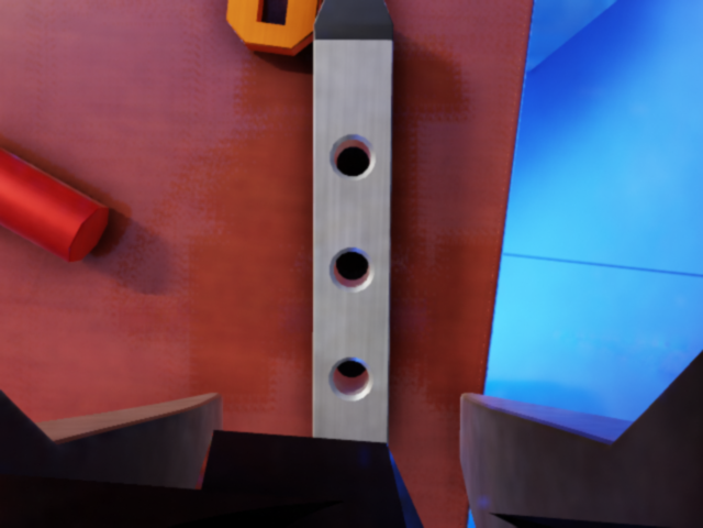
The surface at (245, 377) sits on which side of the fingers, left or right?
Should be left.
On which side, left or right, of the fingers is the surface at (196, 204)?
Should be left.
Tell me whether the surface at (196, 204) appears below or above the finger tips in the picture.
The surface at (196, 204) appears above the finger tips in the picture.
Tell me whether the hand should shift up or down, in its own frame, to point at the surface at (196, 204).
Go up.
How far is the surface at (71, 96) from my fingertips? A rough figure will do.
It's 8 centimeters.
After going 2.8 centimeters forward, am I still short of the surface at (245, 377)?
no
